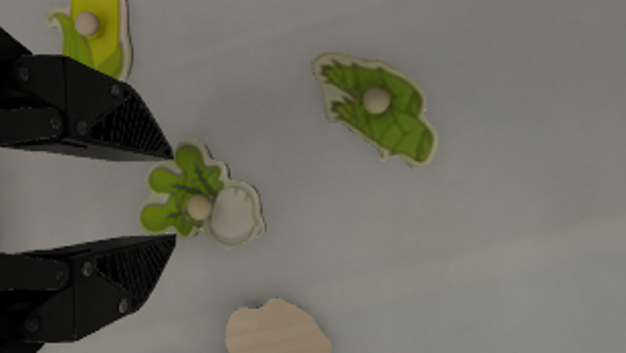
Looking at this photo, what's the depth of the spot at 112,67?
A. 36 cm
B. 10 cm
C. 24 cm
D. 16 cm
C. 24 cm
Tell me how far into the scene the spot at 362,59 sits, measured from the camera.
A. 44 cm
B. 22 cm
B. 22 cm
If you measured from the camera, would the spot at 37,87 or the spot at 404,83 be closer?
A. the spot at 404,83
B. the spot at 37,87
B. the spot at 37,87
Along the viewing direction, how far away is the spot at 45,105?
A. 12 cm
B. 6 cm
A. 12 cm
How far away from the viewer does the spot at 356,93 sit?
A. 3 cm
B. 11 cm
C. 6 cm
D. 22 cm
D. 22 cm
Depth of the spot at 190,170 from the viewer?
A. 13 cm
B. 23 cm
B. 23 cm
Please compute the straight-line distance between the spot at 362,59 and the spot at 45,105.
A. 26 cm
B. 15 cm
B. 15 cm
